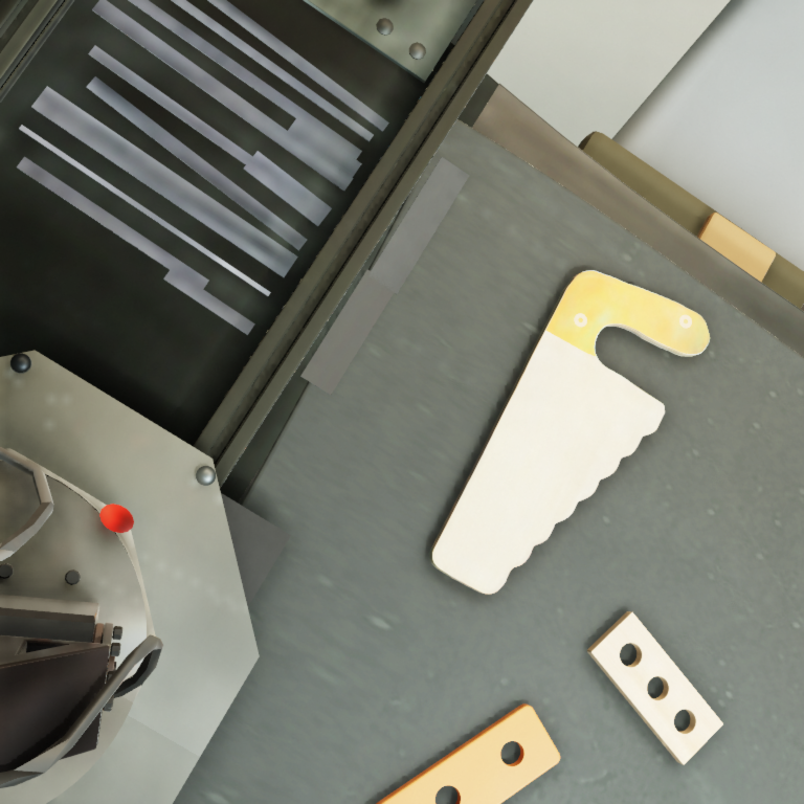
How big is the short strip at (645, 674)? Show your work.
Real span ≈ 7.2 cm
Endpoints: (608, 629), (702, 745)
Apparent span = √((702 − 608)² + (745 − 629)²) = 149 px
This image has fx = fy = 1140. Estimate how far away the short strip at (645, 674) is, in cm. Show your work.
Distance = focal length × real span / apparent span = 1140 × 7.2 / 149 = 55.1 cm
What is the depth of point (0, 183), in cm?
50.6
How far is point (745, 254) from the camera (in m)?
0.786
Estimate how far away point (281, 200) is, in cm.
53.3
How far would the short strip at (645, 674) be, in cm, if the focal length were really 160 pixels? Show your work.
Distance = focal length × real span / apparent span = 160 × 7.2 / 149 = 7.7 cm
